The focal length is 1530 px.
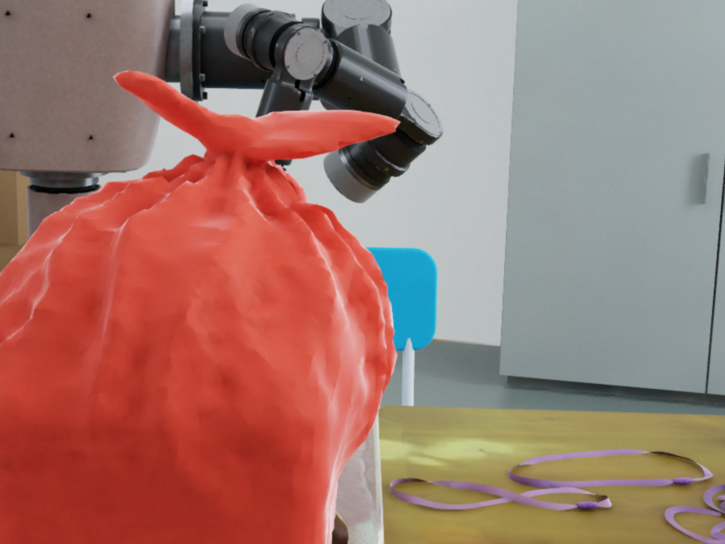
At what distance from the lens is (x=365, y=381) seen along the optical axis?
4.190 ft

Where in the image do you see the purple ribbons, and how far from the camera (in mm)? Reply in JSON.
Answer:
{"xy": [521, 497], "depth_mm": 1748}

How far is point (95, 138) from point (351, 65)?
454 millimetres

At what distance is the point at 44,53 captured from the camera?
1962 mm

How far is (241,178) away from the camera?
128.3 cm

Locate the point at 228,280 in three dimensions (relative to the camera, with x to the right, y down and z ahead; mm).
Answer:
(-105, 7, 1194)

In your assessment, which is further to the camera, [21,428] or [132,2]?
[132,2]

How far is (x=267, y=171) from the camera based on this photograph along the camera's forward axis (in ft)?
4.286

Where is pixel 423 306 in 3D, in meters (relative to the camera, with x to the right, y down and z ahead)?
(0.113, 0.064, 2.797)

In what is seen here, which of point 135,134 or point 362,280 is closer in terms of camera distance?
point 362,280

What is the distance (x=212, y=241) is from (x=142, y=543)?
24.6cm

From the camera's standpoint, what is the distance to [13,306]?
124.8cm

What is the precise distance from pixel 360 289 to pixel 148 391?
21.1cm

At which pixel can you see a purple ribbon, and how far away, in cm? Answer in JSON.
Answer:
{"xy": [600, 453], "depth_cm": 190.7}

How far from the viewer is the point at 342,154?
182.9 centimetres

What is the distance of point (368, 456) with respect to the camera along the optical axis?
1817mm

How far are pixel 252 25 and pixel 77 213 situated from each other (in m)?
0.417

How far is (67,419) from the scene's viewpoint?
3.863 feet

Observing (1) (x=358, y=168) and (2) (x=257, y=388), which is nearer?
(2) (x=257, y=388)
